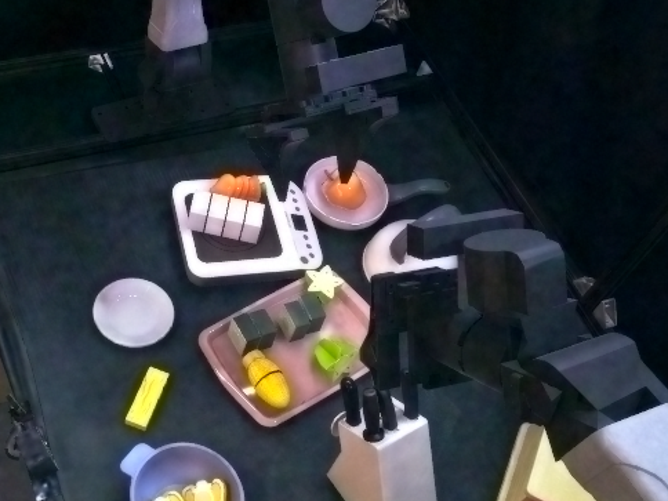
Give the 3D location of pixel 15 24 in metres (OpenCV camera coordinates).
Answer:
(-0.441, -0.316, 1.298)

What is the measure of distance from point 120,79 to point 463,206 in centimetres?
52.0

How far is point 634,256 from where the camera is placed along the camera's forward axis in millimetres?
1209

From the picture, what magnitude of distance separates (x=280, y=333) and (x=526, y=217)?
0.409 m

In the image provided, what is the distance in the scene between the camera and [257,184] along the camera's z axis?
4.046 ft

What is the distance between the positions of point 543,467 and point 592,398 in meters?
0.420

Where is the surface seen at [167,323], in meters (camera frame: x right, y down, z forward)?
(-0.202, 0.089, 1.146)

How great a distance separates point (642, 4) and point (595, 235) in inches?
11.59

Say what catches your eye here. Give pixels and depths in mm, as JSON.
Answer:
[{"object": "white round plate", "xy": [146, 302], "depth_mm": 1165}]

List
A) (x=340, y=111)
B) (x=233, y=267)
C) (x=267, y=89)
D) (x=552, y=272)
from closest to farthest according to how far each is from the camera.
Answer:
(x=552, y=272), (x=340, y=111), (x=233, y=267), (x=267, y=89)

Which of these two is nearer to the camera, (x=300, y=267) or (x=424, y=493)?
(x=424, y=493)

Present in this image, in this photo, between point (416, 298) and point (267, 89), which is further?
point (267, 89)

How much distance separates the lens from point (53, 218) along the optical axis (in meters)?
1.210

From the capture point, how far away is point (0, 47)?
51.72 inches

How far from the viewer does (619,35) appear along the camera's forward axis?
119.6 centimetres

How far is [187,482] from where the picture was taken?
1.036 m

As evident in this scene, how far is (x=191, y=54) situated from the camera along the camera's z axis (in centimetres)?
123.2

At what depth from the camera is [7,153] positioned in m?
1.232
